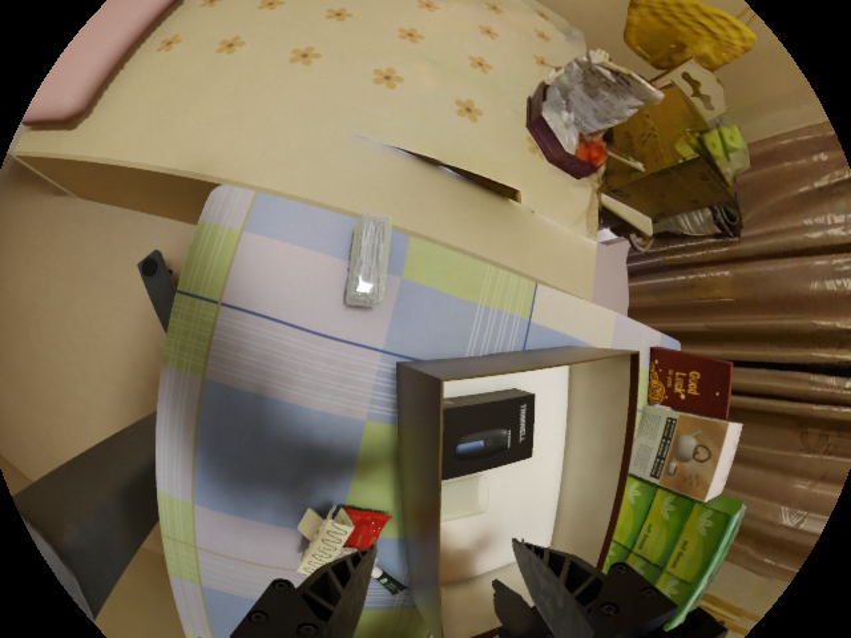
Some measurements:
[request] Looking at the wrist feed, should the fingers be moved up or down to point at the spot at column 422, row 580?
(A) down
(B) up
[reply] (A) down
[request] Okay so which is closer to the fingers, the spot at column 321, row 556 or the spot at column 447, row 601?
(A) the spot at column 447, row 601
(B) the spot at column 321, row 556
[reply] (B) the spot at column 321, row 556
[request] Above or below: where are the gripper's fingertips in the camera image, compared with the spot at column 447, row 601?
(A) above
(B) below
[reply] (A) above
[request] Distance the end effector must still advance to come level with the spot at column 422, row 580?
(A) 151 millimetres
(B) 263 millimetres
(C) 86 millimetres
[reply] (A) 151 millimetres
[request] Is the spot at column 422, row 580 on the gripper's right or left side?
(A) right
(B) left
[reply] (B) left
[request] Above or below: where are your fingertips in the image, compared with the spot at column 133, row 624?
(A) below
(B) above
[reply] (B) above
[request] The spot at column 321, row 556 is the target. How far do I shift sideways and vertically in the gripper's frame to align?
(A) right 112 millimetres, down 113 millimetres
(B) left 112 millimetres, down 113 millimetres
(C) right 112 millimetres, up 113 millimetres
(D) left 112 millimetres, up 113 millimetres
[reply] (B) left 112 millimetres, down 113 millimetres
